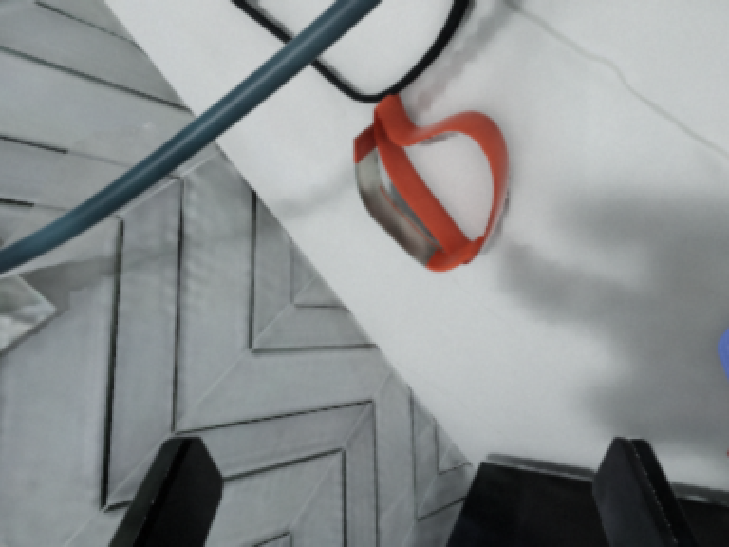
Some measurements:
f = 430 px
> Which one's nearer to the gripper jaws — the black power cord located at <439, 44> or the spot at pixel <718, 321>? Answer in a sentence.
The hand is nearer to either the black power cord located at <439, 44> or the spot at pixel <718, 321>, and that one is the black power cord located at <439, 44>.
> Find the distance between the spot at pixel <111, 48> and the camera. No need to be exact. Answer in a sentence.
The spot at pixel <111, 48> is at a depth of 13in.
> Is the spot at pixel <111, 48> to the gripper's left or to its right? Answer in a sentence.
In the photo, the spot at pixel <111, 48> is found to the left of the gripper.
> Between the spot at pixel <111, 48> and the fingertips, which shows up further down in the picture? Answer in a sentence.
In the picture, the fingertips appear further down.
